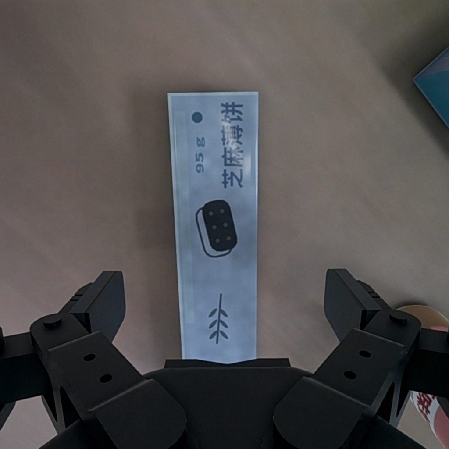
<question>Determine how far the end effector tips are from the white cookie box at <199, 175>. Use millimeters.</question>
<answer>58 mm.</answer>
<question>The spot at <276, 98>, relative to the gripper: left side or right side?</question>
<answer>Right.</answer>
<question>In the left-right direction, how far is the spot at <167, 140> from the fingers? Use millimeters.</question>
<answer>36 mm left.</answer>
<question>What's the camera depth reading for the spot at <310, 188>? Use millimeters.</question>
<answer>227 mm.</answer>
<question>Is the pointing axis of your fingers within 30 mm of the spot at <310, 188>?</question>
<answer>No.</answer>
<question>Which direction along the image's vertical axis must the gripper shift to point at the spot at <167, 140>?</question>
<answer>Up.</answer>
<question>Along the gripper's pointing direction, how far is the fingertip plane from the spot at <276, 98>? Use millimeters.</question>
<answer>85 mm.</answer>
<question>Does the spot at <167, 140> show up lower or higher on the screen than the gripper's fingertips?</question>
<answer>Higher.</answer>
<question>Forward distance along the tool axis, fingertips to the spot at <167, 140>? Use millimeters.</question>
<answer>85 mm.</answer>
